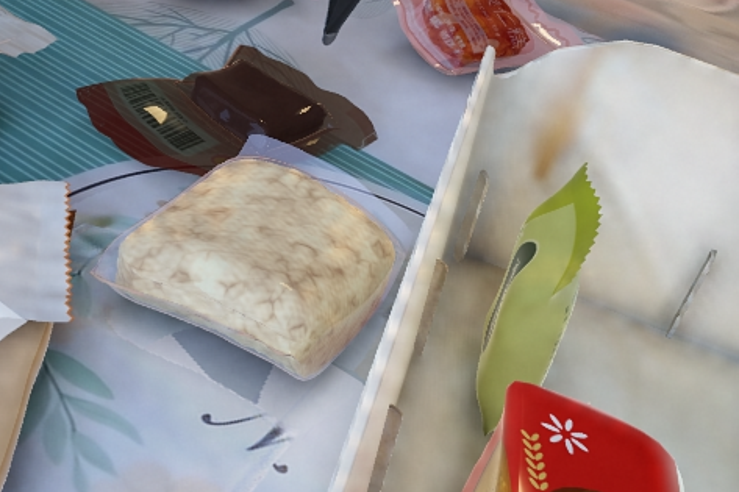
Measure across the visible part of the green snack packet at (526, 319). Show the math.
Real size: about 7.6 cm
Opposite edges: (483, 431), (586, 167)
Size in the image = sqrt((586 - 483)^2 + (431 - 167)^2) = 283 px
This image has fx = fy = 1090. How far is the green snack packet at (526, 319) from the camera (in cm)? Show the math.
Distance from the camera = focal length * real size / size in the image = 1090 * 7.6 / 283 = 29.3 cm
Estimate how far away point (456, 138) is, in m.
0.24
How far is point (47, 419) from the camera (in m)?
0.27
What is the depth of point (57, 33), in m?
0.42
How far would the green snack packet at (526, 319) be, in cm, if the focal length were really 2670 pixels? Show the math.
Distance from the camera = focal length * real size / size in the image = 2670 * 7.6 / 283 = 71.7 cm
